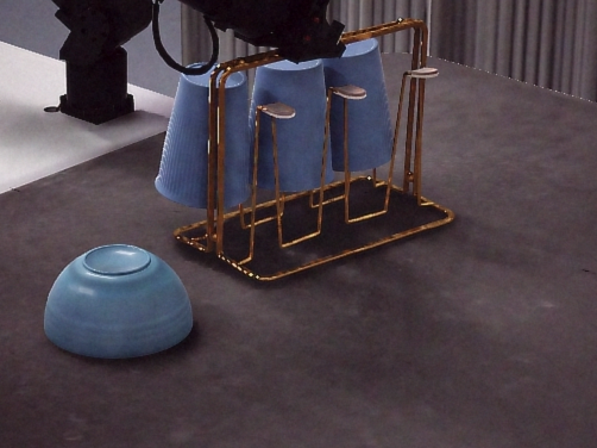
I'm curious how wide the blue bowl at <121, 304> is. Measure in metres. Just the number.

0.11

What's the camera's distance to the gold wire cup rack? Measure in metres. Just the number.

1.64

